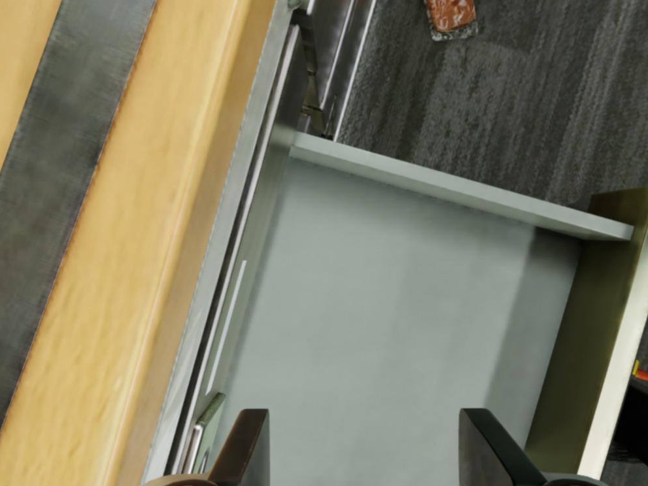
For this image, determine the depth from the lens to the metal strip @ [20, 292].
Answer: The metal strip @ [20, 292] lies at roughly 15.6 cm from the camera.
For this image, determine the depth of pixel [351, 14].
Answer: Pixel [351, 14] lies at roughly 42.4 cm from the camera.
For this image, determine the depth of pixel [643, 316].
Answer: Pixel [643, 316] lies at roughly 32.2 cm from the camera.
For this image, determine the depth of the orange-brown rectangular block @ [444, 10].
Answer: The orange-brown rectangular block @ [444, 10] lies at roughly 108.2 cm from the camera.
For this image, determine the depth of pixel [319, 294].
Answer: Pixel [319, 294] lies at roughly 40.1 cm from the camera.
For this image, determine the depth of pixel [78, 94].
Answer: Pixel [78, 94] lies at roughly 15.4 cm from the camera.
